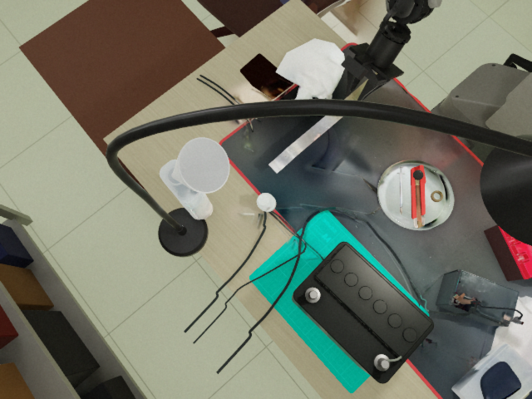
Looking at the black car battery at (345,295), how wide is it? approx. 0.131 meters
Tell me the actual length of the black car battery at (345,295). approx. 0.193 meters
Any idea how wide the round silver disc is? approx. 0.157 meters
